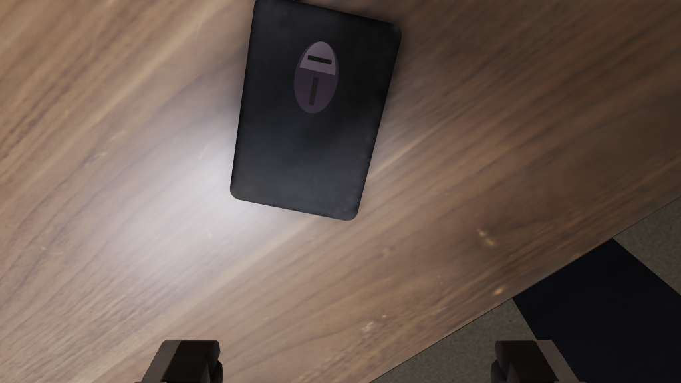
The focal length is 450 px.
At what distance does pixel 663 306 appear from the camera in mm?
437

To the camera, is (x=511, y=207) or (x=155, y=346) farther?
(x=155, y=346)

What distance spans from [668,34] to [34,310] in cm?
36.1

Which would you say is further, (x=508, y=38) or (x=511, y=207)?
(x=511, y=207)

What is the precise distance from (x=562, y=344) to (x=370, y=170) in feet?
1.240

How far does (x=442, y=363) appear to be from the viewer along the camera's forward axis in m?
1.374

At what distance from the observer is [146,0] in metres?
0.199

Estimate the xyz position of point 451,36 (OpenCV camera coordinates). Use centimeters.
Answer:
(5.1, -7.0, 20.4)

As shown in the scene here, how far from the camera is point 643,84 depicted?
211 millimetres

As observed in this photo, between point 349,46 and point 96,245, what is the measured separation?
172 mm

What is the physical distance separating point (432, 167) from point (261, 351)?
15.1 cm

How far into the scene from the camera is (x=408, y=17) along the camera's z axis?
7.92 inches

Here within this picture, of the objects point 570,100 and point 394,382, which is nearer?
point 570,100

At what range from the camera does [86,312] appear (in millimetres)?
262

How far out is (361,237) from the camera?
24.2 cm

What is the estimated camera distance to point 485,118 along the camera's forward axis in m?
0.218

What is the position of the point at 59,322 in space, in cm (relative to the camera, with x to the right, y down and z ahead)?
(-16.6, 7.8, 26.4)
